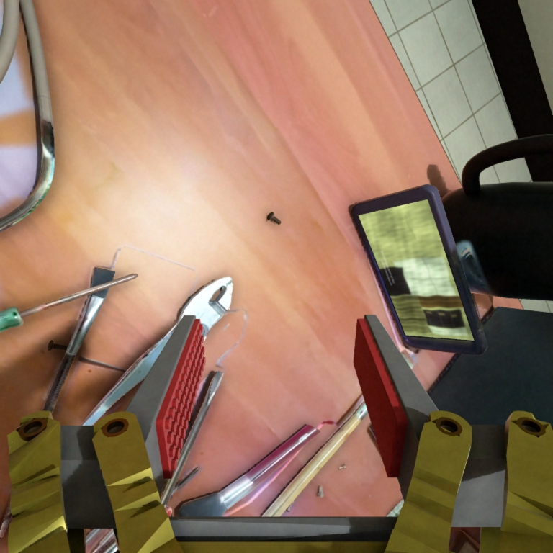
Estimate how far the tablet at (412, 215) sits to the left or right of the gripper tips.
Options: 11 cm to the left | 11 cm to the right
11 cm to the right
How far do I shift left or right to line up with the green screwdriver at (14, 315)?
Options: 16 cm to the left | 16 cm to the right
16 cm to the left
pointing at the paint brush at (300, 482): required horizontal and vertical move
Options: 2 cm to the right, 22 cm down | 2 cm to the right, 22 cm up
2 cm to the right, 22 cm down
